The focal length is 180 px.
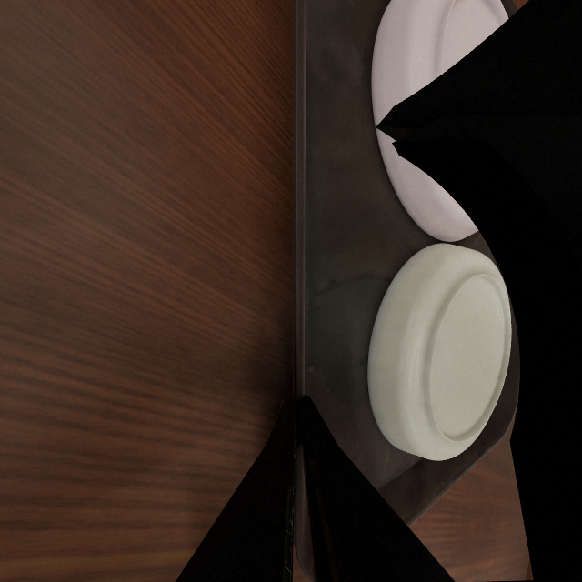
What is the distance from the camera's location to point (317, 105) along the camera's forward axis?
0.327ft

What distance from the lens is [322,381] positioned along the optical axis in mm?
112

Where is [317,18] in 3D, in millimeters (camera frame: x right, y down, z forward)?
(14, -143, 97)

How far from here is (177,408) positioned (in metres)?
0.082

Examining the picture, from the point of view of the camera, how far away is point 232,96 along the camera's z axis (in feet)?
0.275

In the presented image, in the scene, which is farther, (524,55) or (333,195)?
(333,195)

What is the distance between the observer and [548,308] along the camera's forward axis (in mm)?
11

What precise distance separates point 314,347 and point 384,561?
7.7 centimetres

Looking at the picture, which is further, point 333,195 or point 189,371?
point 333,195

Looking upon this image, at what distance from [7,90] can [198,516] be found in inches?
7.03

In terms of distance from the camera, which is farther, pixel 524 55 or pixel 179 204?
pixel 179 204

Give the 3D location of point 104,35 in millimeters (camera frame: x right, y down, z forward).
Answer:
(-66, -91, 65)

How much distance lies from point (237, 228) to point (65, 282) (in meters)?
0.065

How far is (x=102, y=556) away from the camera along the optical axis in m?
0.073

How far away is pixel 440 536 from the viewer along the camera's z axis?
19.4cm

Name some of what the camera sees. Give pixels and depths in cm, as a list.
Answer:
- white plate [410,377]: 11.3 cm

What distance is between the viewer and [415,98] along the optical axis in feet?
0.037

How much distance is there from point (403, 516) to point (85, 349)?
0.219 m
